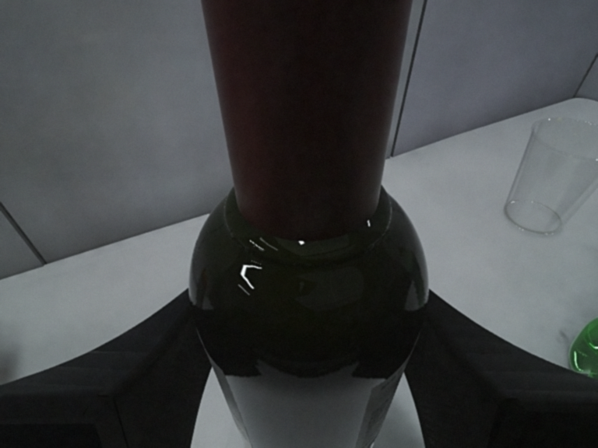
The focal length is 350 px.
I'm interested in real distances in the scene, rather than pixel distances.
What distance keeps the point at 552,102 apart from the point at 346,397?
690 mm

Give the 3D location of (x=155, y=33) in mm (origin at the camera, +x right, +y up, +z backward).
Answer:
(-105, 140, -253)

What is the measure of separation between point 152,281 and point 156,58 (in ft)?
0.609

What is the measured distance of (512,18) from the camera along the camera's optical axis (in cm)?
40.7

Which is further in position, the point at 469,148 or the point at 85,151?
the point at 469,148

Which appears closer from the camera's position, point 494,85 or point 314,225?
point 314,225

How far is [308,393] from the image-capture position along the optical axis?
70 mm

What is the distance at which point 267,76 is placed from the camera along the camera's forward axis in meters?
0.044

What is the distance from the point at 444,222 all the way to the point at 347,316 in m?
0.332

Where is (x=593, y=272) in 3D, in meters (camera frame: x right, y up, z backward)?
(0.265, -0.044, -0.311)

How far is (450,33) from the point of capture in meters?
0.374

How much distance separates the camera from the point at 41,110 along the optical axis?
252 mm

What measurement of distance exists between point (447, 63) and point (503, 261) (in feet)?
0.770

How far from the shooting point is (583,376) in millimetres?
62

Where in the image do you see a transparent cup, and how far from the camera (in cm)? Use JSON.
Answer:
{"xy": [552, 180], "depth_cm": 30.3}

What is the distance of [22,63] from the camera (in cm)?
23.1

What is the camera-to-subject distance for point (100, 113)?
270 mm

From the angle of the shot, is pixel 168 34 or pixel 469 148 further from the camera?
pixel 469 148
